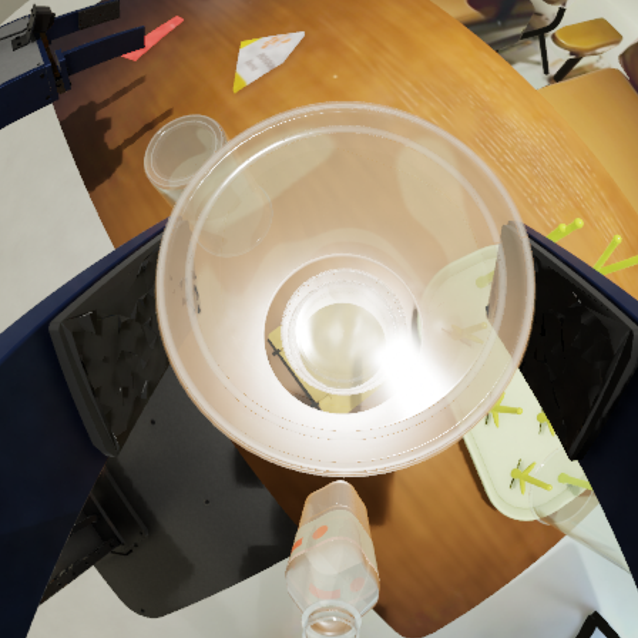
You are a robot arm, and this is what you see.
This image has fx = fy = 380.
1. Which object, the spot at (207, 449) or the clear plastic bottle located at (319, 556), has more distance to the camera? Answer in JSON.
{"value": "spot at (207, 449)"}
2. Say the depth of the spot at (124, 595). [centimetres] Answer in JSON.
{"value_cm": 60.0}
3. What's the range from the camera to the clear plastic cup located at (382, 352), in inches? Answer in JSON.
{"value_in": 2.4}
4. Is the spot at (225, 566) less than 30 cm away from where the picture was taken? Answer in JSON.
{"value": false}
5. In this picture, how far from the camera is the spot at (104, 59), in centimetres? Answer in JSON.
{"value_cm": 27.5}
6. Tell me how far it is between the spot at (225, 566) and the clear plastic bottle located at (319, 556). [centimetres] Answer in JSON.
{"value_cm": 53.3}
